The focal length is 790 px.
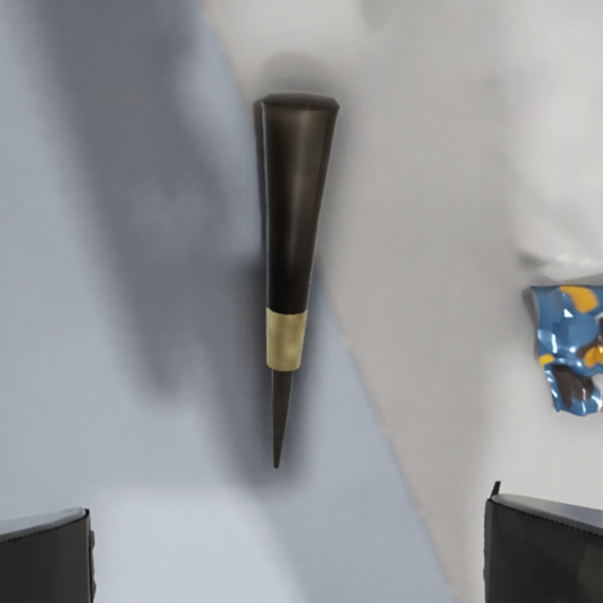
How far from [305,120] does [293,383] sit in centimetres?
7.6

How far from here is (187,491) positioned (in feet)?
0.769

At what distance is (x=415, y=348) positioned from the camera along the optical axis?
0.215 metres

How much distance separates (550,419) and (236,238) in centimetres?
10.0

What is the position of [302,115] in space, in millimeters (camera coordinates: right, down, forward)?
(0, -41, 177)

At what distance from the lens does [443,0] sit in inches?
7.25

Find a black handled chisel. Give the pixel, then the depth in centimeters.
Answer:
(293, 168), 18.3 centimeters

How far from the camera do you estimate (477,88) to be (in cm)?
19.1

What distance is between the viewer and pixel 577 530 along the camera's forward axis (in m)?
0.072

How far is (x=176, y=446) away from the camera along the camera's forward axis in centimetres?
22.9

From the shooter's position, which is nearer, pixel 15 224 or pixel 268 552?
pixel 15 224

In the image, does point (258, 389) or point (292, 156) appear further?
point (258, 389)

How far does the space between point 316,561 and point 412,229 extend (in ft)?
0.352

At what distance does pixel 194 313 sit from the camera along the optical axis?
0.703 ft

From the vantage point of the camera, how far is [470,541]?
0.237 meters

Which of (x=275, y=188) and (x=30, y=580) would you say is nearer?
(x=30, y=580)

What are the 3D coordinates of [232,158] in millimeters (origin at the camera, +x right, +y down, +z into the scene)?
(-17, -36, 199)
